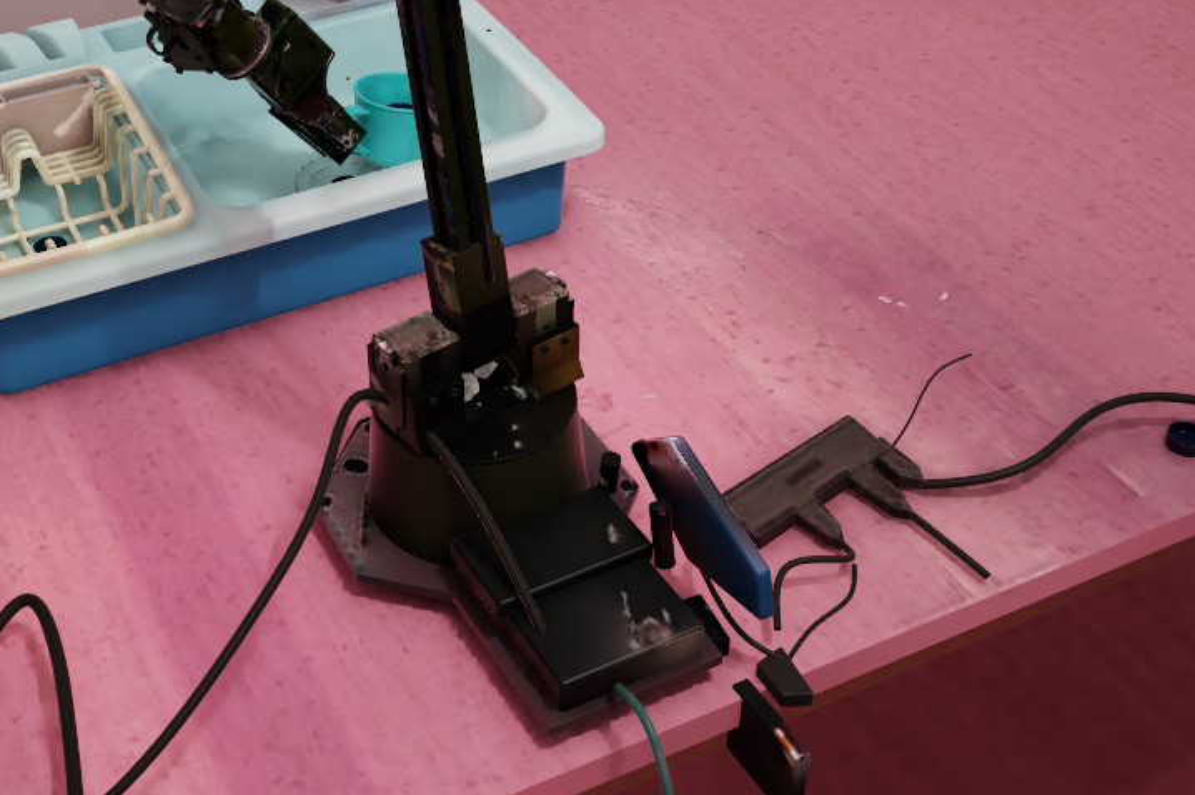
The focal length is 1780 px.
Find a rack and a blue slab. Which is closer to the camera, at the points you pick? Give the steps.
Rack: at (65, 122), depth ≈ 112.4 cm
Blue slab: at (673, 511), depth ≈ 85.2 cm
Depths: 85.2 < 112.4
Closer to the camera: blue slab
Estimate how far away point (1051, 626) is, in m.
1.838
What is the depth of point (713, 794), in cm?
168.6
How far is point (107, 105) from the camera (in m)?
1.097
